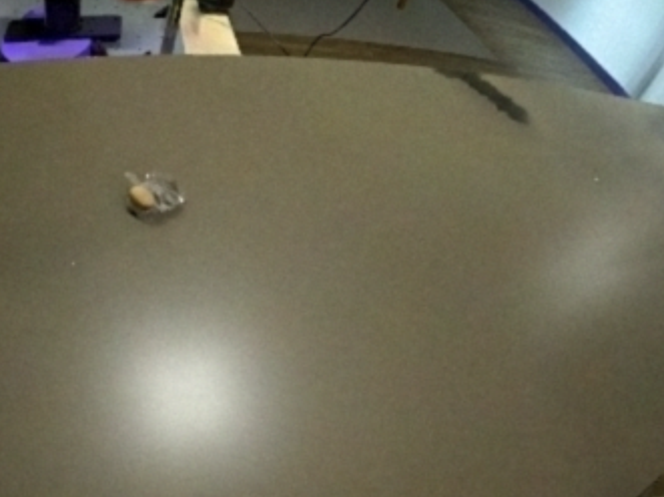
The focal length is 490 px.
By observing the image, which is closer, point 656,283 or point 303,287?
point 303,287

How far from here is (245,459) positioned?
0.308 meters

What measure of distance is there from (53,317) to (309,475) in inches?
8.66

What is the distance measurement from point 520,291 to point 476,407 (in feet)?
0.494

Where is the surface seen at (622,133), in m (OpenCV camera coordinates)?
(0.585, -0.219, 0.834)

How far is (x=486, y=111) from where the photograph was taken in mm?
686

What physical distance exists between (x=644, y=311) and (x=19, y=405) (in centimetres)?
66.4

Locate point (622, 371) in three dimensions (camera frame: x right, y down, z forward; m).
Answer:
(0.320, 0.139, 0.459)

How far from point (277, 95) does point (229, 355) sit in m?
0.333

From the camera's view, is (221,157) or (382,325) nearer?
(382,325)

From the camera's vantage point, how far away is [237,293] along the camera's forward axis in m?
0.384

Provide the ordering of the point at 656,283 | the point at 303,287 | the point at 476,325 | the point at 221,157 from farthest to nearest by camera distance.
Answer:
the point at 656,283 > the point at 221,157 > the point at 476,325 > the point at 303,287

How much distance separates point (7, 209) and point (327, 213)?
299 mm

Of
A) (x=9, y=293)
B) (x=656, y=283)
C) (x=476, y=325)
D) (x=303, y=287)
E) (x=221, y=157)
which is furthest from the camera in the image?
(x=656, y=283)

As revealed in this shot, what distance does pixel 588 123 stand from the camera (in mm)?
797

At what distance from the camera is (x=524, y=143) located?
0.666 meters

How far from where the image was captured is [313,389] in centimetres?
35.5

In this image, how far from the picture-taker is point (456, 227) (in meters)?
0.509

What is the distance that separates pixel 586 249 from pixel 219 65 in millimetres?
518

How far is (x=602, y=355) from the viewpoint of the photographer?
464 mm

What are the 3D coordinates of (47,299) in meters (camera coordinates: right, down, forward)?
(-0.216, 0.042, 0.325)

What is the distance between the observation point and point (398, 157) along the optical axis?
550 mm

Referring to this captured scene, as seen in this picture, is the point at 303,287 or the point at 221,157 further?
the point at 221,157
